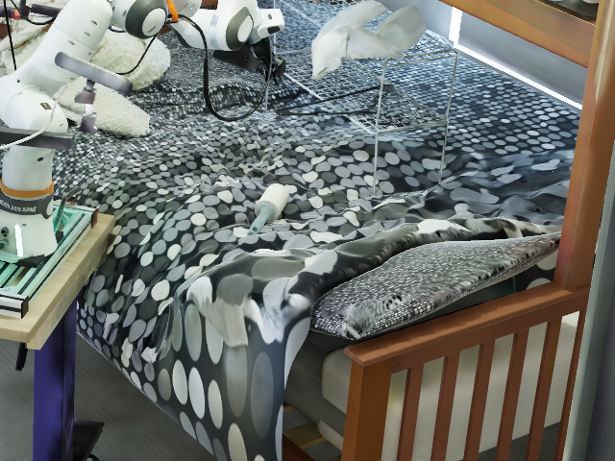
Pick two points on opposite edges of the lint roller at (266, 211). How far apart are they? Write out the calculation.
Real span ≈ 6.1 cm
Edge pixels: (256, 204), (276, 218)
Apparent span = √((276 - 256)² + (218 - 204)²) = 24 px
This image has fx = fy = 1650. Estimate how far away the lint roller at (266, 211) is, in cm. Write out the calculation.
Distance from the camera = focal length · real span / apparent span = 1650 · 6.1 / 24 = 419.4 cm
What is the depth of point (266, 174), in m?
4.311
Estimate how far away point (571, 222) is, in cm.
350.2
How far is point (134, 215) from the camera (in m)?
4.083
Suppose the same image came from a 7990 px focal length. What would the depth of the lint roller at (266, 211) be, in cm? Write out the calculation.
Distance from the camera = focal length · real span / apparent span = 7990 · 6.1 / 24 = 2030.8 cm
